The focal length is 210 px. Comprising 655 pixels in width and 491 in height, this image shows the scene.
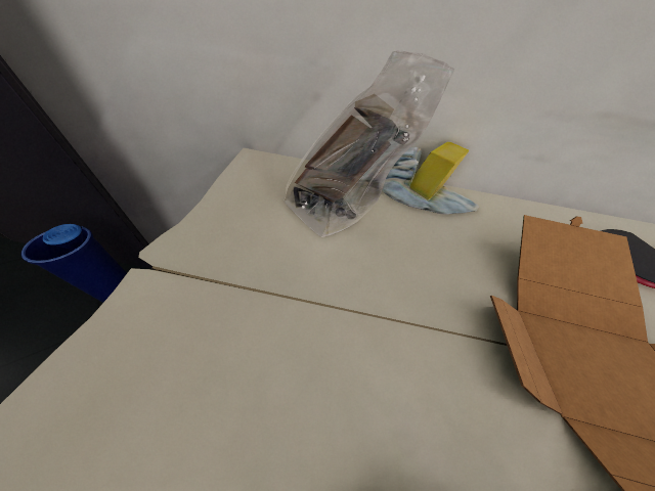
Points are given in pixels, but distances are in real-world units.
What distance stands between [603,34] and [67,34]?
3.365 feet

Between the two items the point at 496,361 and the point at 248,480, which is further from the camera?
the point at 496,361

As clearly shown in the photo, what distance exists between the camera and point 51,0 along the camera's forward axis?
0.417 metres

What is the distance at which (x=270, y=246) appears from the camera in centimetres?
35.9

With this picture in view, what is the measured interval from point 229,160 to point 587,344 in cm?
82.9

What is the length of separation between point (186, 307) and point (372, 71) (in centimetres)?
53.0

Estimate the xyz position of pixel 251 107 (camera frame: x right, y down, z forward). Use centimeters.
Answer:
(-18.3, -33.1, 50.3)

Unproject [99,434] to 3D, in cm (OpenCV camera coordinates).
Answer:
(-20.7, 17.2, 19.1)

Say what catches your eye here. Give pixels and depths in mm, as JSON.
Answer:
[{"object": "yellow block", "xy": [437, 160], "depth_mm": 437}, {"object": "clear plastic bag", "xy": [347, 168], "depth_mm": 313}, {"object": "blue container", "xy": [62, 244], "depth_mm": 747}, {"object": "cardboard packaging", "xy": [602, 363], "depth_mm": 283}]

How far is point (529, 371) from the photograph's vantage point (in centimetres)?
24.5

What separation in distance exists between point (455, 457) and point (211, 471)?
0.230 m

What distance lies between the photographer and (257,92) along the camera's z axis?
47.7 cm

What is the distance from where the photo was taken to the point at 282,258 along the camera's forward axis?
345mm

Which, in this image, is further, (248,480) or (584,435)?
(584,435)

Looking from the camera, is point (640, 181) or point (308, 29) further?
point (640, 181)

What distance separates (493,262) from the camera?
0.392 meters

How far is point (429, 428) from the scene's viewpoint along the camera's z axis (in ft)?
0.721

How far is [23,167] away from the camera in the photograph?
2.440ft
